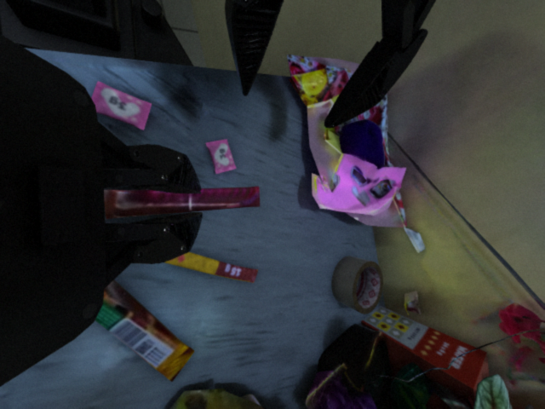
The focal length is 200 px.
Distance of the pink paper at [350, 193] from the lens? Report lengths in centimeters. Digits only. 32.7
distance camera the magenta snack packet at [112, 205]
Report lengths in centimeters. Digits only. 15.9
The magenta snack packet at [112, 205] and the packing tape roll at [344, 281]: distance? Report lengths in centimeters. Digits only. 34.3
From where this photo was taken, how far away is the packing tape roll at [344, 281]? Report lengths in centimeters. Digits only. 34.6
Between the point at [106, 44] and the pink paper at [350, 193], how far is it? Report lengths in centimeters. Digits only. 70.1
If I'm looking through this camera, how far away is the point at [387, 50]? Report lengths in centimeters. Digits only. 16.5
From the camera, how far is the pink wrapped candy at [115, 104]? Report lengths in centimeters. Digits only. 19.4
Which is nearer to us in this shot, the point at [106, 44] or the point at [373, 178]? point at [373, 178]
